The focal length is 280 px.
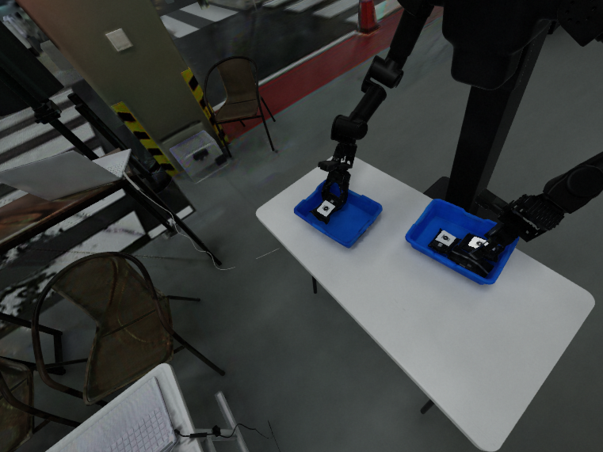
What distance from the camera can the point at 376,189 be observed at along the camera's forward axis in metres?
1.253

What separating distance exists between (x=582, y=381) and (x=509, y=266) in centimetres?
92.9

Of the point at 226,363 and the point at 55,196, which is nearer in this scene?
the point at 55,196

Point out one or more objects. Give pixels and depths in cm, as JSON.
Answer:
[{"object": "laptop", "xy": [62, 182], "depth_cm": 136.4}]

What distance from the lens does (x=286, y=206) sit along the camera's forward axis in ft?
4.381

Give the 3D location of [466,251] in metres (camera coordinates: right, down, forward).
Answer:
(0.614, 0.093, 0.960)

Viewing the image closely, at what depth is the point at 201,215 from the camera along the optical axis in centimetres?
258.6

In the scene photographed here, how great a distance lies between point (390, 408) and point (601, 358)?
1.078 metres

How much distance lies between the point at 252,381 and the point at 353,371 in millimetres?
578

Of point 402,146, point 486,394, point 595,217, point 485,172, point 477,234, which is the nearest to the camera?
point 486,394

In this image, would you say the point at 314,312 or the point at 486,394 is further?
the point at 314,312

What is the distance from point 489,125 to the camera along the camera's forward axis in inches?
40.48

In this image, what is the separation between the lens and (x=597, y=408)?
1.134m

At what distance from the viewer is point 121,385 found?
1384 mm

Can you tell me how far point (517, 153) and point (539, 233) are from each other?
6.528 feet

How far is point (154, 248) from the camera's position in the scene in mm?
2487

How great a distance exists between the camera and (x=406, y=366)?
0.809 metres

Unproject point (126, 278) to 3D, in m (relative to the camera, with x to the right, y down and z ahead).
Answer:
(-0.899, 0.271, 1.566)
